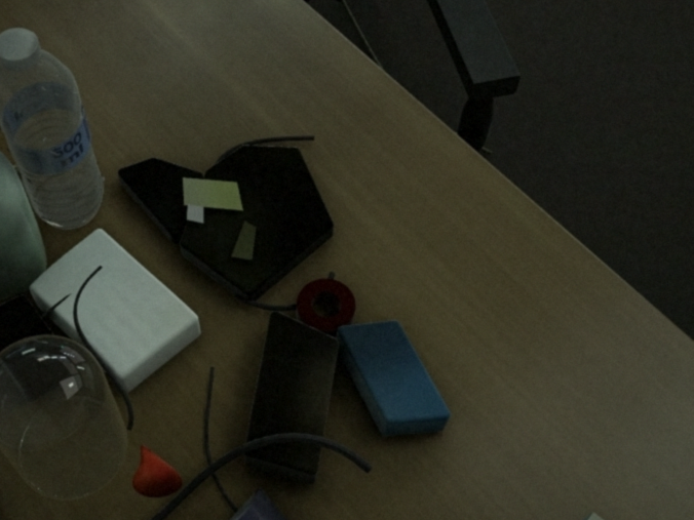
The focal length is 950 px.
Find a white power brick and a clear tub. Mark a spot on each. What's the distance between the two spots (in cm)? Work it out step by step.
White power brick: at (111, 319), depth ≈ 73.9 cm
Clear tub: at (54, 417), depth ≈ 60.1 cm
Difference across the image ≈ 5.7 cm
Depth difference = 73.9 - 60.1 = 13.8 cm
Total distance = sqrt(difference across the image^2 + depth difference^2) = sqrt(5.7^2 + 13.8^2) = 14.9 cm
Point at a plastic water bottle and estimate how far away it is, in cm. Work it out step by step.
Location: (32, 105)
Opposite edges: (10, 152), (89, 129)
Size in pixels = sqrt((89 - 10)^2 + (152 - 129)^2) = 82 px
Actual size ≈ 6.2 cm
Distance from the camera = focal length * actual size / size in pixels = 950 * 6.2 / 82 = 71.8 cm
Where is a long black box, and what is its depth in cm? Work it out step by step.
Location: (297, 344)
Opposite edges: (257, 376), (331, 390)
Size in pixels = sqrt((331 - 257)^2 + (390 - 376)^2) = 75 px
Actual size ≈ 5.7 cm
Distance from the camera = focal length * actual size / size in pixels = 950 * 5.7 / 75 = 72.2 cm
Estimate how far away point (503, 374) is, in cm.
76.0
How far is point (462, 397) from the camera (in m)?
0.75
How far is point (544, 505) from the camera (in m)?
0.71
